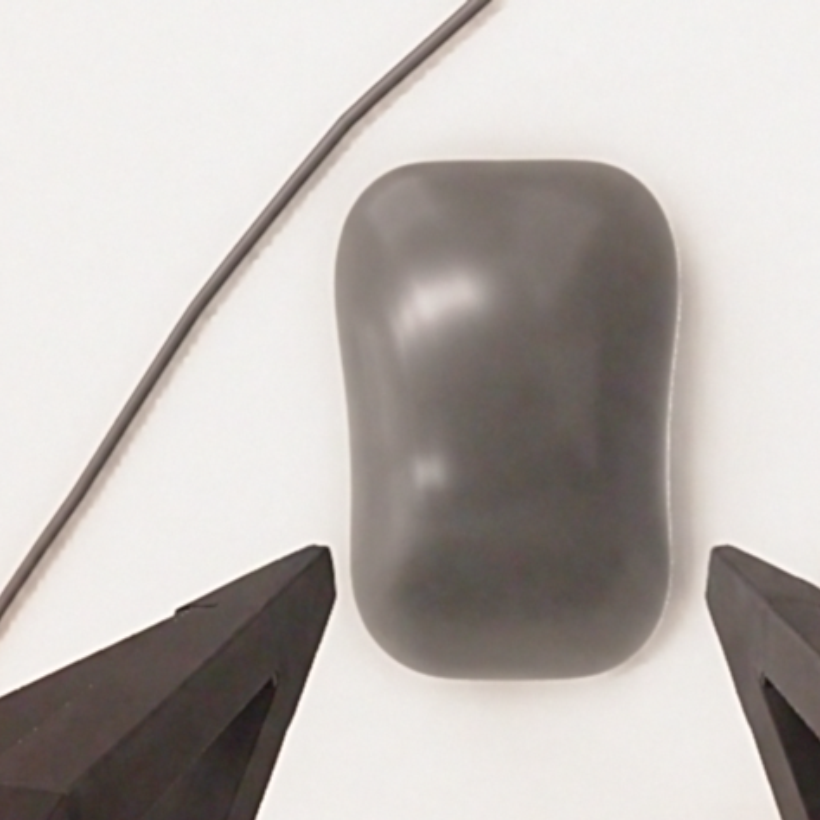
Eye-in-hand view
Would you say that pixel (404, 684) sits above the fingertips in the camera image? No.
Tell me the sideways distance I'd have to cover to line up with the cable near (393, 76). 0.9 in left, approximately.
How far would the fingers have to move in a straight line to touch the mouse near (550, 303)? I'd put it at 1.7 in.
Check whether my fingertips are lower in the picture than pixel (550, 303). Yes.
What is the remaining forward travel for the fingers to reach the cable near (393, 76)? About 2.8 in.
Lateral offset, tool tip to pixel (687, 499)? Probably 1.4 in right.
